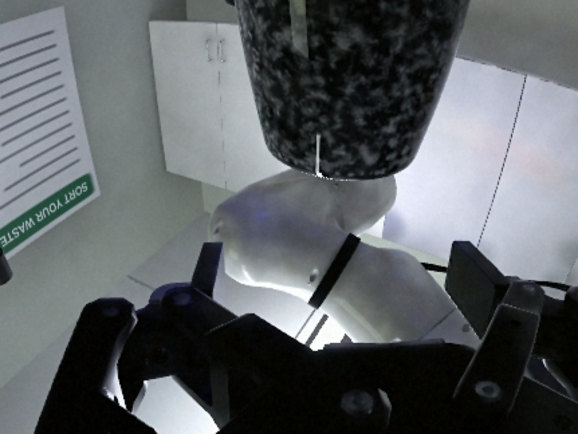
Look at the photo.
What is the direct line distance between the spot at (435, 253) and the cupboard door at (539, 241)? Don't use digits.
forty-nine centimetres
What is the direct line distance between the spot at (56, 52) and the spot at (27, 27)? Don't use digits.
twenty centimetres
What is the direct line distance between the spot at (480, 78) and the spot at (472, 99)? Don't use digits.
nine centimetres
